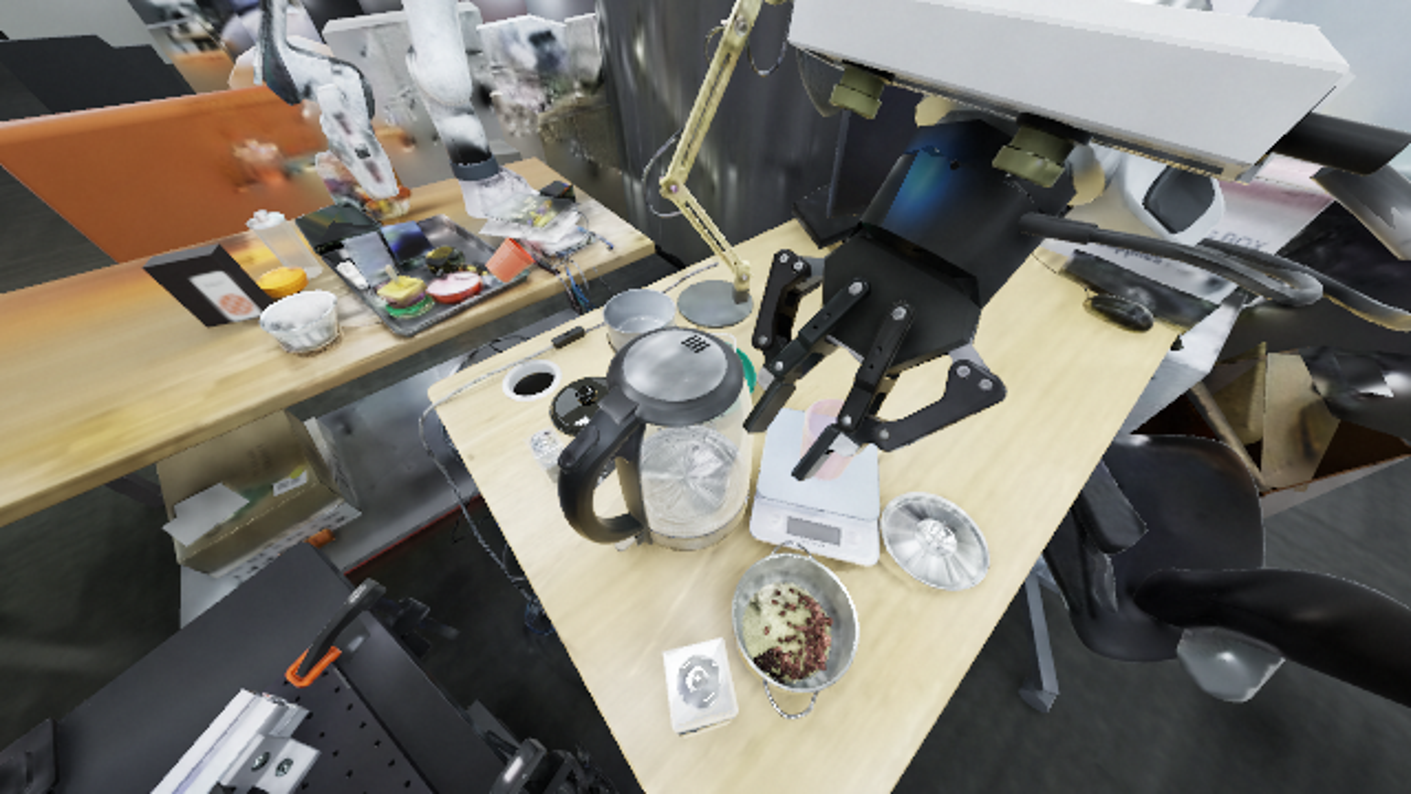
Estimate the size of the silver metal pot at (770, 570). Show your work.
Real size ≈ 12.3 cm
Edge pixels: (749, 670), (839, 580)
Size in the image = √((839 - 749)² + (670 - 580)²) = 127 px
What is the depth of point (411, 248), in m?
1.06
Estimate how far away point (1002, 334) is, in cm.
74.7
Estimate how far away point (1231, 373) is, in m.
1.22
